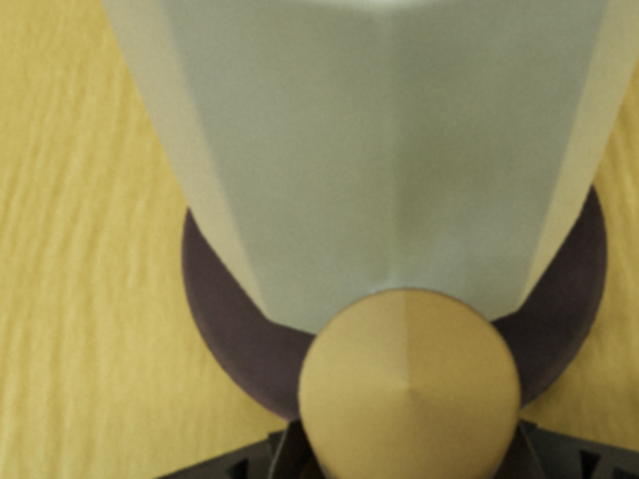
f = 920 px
How much deeper does the surface at (638, 126) sit in the image than the surface at (407, 420)? Roughly is fine. Answer: 14cm
please estimate depth for the surface at (438, 340)
Roughly is fine. Answer: 10cm
What is the range offset of the surface at (111, 82) behind the surface at (380, 202)? Roughly is fine. Answer: 13cm
Is it more than 5cm from the camera to the surface at (458, 458)? Write 1 for yes and 0 for no. Answer: 1
Camera distance of the surface at (342, 147)? Roughly is fine. Answer: 11cm
